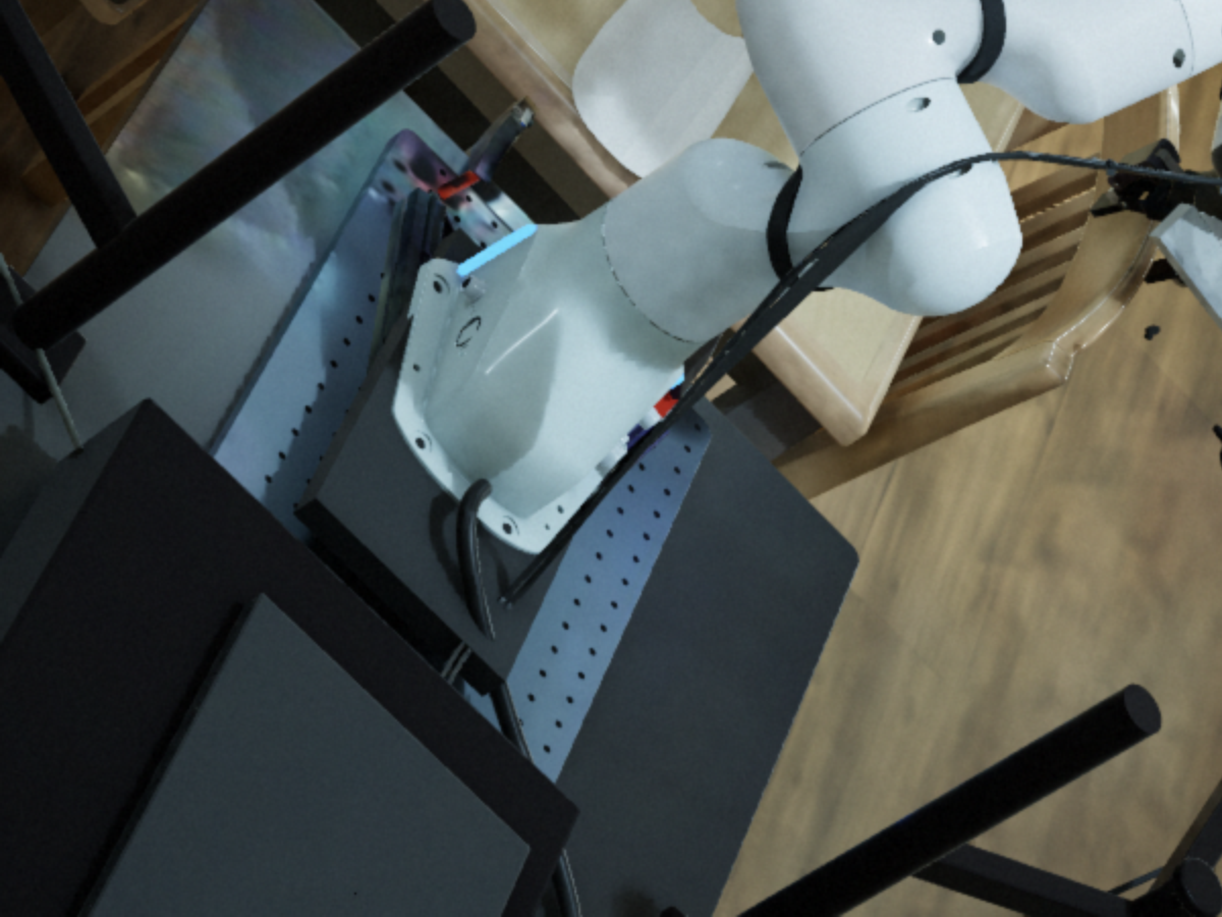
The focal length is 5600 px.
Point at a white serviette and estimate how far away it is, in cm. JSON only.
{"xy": [654, 47], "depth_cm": 409.4}
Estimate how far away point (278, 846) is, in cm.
318.5
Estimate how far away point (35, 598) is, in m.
3.173
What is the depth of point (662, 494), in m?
3.772
